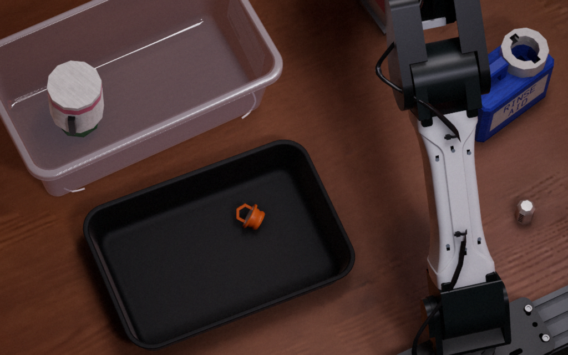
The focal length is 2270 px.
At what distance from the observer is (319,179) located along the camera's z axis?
255.3 centimetres

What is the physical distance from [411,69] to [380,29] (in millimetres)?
438

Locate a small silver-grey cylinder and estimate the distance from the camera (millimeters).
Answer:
(525, 214), 2565 millimeters

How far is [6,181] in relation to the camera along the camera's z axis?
2596 mm

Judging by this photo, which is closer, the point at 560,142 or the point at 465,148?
the point at 465,148

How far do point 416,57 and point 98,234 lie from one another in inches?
19.25

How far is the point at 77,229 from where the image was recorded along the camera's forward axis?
2.572 meters

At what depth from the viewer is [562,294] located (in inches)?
99.66

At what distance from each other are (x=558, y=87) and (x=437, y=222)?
15.88 inches

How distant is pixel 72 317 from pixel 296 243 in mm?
265

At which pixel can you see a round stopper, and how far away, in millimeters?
(250, 219), 2549 millimeters

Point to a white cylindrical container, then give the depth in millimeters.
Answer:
[82, 89], 2551 millimeters

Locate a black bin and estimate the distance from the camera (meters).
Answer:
(191, 282), 2.542 meters

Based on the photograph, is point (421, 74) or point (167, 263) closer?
point (421, 74)

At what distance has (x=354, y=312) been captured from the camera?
2536 mm

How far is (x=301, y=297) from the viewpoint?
254.2 cm

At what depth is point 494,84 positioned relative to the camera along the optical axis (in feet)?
8.453

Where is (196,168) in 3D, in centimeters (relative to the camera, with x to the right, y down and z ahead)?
(-10.1, -1.0, 261.0)

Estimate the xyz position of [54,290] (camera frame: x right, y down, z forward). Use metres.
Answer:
(-0.256, 0.126, 2.538)

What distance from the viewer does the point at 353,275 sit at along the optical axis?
2.556 metres
